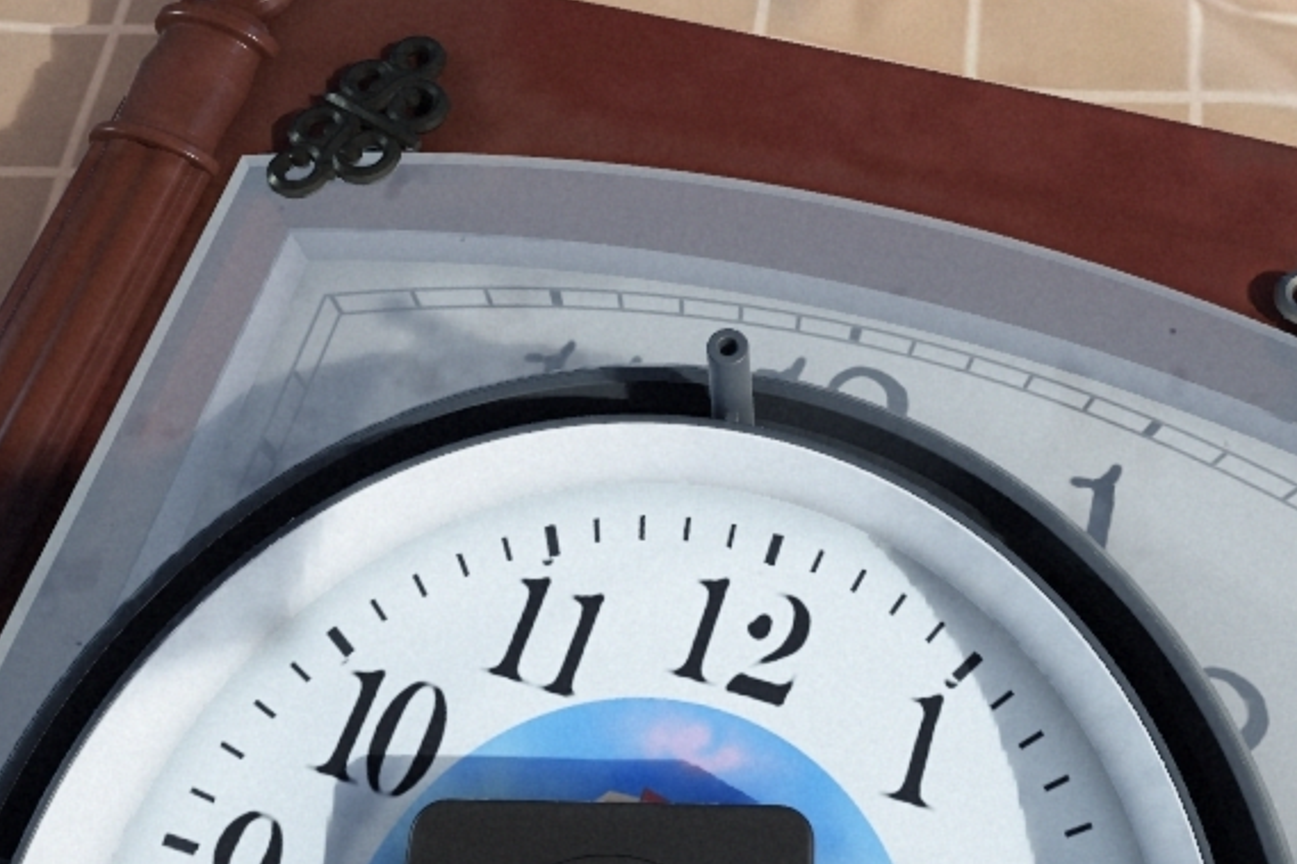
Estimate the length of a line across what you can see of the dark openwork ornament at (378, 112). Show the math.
True size ~ 4.4 cm
Opposite edges: (285, 198), (446, 51)
Size in the image = sqrt((446 - 285)**2 + (198 - 51)**2) = 218 px
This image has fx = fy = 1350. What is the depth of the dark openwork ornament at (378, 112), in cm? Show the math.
Distance = focal length * true size / size in the image = 1350 * 4.4 / 218 = 27.2 cm
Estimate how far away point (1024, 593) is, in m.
0.201
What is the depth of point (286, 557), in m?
0.202
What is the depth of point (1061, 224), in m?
0.256
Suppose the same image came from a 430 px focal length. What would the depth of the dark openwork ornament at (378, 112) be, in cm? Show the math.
Distance = focal length * true size / size in the image = 430 * 4.4 / 218 = 8.7 cm
